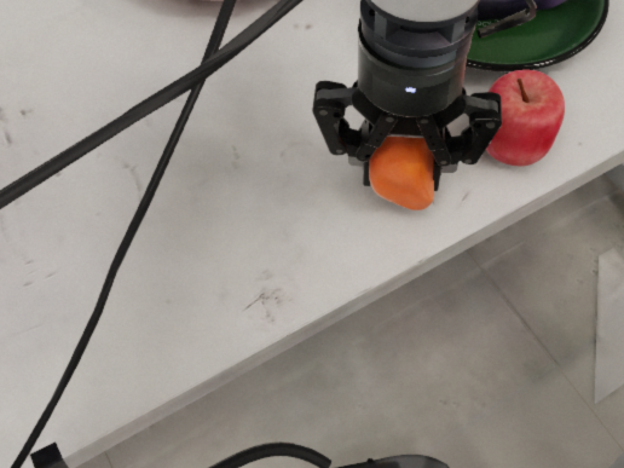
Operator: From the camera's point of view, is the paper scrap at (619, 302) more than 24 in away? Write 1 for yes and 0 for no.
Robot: 1
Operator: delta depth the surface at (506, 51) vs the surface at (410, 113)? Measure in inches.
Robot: 8.5 in
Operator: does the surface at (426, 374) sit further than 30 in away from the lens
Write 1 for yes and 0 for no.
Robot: 1
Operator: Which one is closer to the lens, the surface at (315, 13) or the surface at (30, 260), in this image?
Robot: the surface at (30, 260)
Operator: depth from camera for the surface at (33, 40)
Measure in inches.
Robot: 30.8 in
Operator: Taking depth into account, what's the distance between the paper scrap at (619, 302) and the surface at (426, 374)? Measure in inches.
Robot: 12.8 in
